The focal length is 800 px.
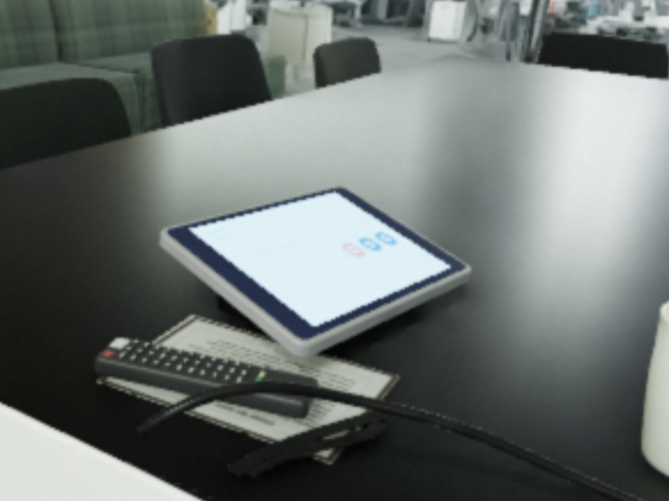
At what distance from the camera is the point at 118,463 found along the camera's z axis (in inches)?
9.52

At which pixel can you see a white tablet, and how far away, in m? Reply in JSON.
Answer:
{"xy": [325, 251], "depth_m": 0.751}

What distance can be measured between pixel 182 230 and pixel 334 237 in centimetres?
15.5

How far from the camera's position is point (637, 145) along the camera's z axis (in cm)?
165.9

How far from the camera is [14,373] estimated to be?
1.942 feet

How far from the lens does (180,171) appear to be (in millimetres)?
1176

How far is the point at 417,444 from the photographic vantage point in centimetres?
56.6

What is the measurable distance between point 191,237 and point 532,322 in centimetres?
33.4

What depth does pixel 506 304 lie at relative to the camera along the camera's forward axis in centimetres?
82.2

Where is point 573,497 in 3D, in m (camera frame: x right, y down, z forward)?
(0.152, 0.159, 0.531)

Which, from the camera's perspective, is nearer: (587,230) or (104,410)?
(104,410)

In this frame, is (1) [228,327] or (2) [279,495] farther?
(1) [228,327]

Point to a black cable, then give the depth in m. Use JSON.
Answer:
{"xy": [571, 476], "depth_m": 0.503}

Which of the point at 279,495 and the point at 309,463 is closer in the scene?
the point at 279,495

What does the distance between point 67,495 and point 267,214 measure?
539mm

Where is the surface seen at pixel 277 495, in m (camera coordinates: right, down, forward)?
(-0.036, 0.152, 0.494)

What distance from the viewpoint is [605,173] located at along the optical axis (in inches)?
55.38

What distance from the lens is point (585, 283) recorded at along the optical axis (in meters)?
0.90

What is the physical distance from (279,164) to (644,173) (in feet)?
2.08
